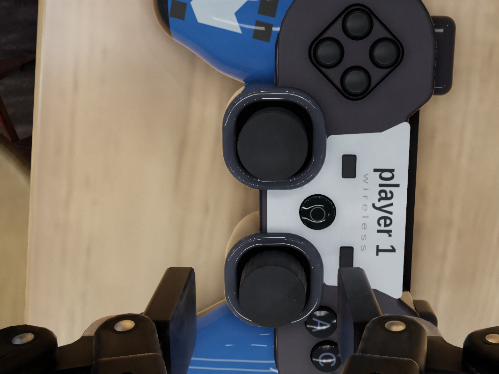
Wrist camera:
To center the surface at (125, 73) on the tool axis, the gripper moves 5 cm to the left and 6 cm up.
The camera is separated from the surface at (125, 73) by 24 cm.
To bring the tool in line with the surface at (74, 110), nudge it left.
Relative to my fingers, the surface at (211, 87) is on my left.
Along where the gripper points, the separation between its tips and the surface at (211, 87) is 7 cm.
